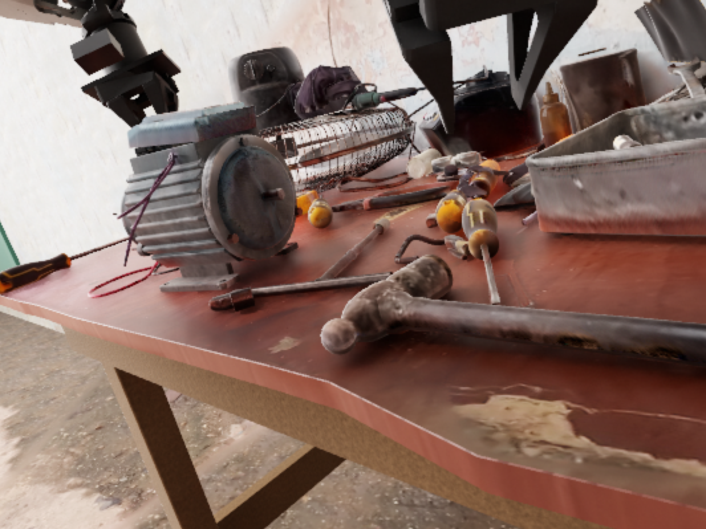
Q: Distance of the wire cage fan at 272,72 from camera < 0.7 m?
A. No
B. Yes
A: A.
Q: Is it the case that the green handled soldering iron at 357,104 lies farther from the camera than the surface at 653,304?
A. No
B. Yes
A: B.
Q: distance from camera to the surface at 680,230?
A. 2.982 m
B. 1.417 m
C. 0.320 m
D. 0.673 m
A: C.
Q: camera to the long screwdriver at 63,260 longer than camera to the surface at 645,509?
A. No
B. Yes
A: B.
Q: distance the wire cage fan at 272,72 and the green handled soldering iron at 357,104
A. 0.080 m
B. 0.160 m
A: B.
Q: What's the straight distance from the long screwdriver at 63,260 over to the surface at 360,338?
A. 0.639 m
B. 1.731 m
C. 1.051 m
A: A.
